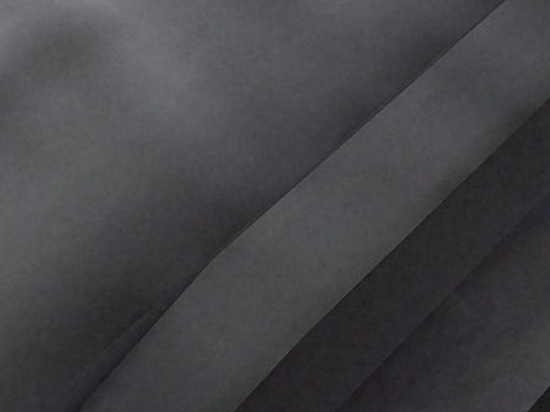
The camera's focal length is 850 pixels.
Input: Camera distance of the point at (166, 265), in millimeters?
Output: 38 millimetres
Input: What distance is the point at (291, 109) from the camera at, in millimeters?
Output: 41 millimetres
Input: What's the camera depth reading for the point at (15, 108), in millimeters?
Output: 40 millimetres
Input: ok so the point at (502, 297) and the point at (140, 123), which one is further away from the camera in this shot
Output: the point at (502, 297)
Input: does the camera sit more than 87 millimetres from the point at (443, 65)
(yes/no)
Output: no
Input: Work out how far the point at (140, 123) is from the point at (443, 65). [millimeters]
Output: 15 millimetres
Input: How far away from the viewer does the point at (383, 311) sit, in millimeters?
Output: 40 millimetres
